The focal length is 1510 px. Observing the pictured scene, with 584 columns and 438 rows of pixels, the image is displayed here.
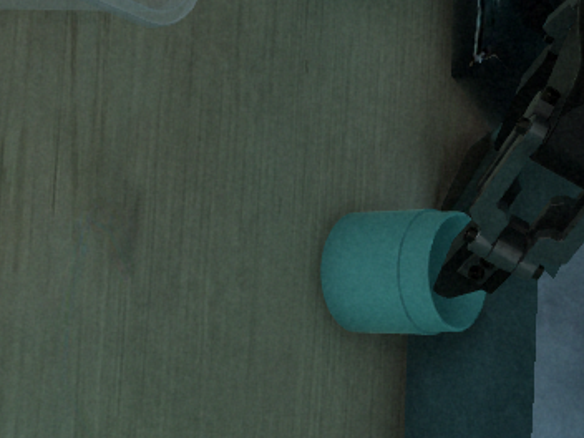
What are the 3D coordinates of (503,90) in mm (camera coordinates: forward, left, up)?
(708, -99, 60)

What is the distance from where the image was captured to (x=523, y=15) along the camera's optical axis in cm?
69.9

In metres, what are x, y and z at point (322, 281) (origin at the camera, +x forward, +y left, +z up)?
(0.622, -0.013, -0.026)

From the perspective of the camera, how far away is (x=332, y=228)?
2.063 feet

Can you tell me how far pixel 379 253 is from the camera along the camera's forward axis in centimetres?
60.6

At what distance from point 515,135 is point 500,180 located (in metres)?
0.016

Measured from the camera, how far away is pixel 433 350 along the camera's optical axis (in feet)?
2.152

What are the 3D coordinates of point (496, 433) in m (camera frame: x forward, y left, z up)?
(0.615, -0.084, -0.088)

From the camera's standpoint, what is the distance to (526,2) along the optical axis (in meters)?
0.702

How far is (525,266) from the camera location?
0.489m

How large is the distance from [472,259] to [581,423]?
132 millimetres

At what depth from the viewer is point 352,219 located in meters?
0.628

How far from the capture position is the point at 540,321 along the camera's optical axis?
609 mm

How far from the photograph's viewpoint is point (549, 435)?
0.605 metres
